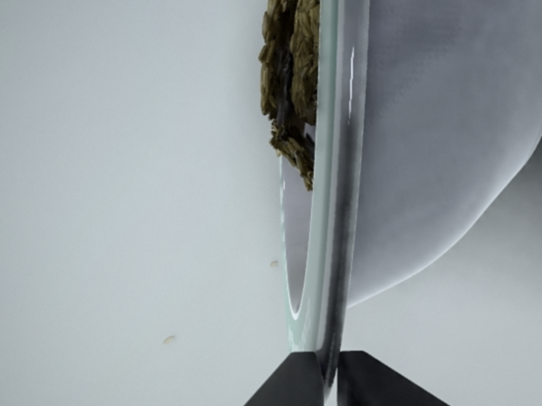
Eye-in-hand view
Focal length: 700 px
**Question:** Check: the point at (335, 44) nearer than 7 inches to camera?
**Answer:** yes

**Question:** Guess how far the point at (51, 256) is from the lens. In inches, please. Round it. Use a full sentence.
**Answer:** Measured from the camera, the point at (51, 256) is 13 inches away.

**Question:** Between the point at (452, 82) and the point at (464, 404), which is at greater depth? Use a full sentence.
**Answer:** Of the pair the point at (452, 82) and the point at (464, 404), the one farther out is the point at (464, 404).

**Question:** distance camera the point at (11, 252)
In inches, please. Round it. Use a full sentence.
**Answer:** In camera coordinates, the point at (11, 252) has a depth of 14 inches.

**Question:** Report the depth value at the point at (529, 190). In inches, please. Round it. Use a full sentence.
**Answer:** The point at (529, 190) has a depth from the camera of 7 inches.

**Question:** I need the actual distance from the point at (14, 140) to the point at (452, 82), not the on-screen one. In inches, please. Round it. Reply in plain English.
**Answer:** Straight-line distance, the point at (14, 140) to the point at (452, 82): 11 inches.

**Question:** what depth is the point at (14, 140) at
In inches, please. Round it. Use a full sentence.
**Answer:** In camera coordinates, the point at (14, 140) has a depth of 14 inches.

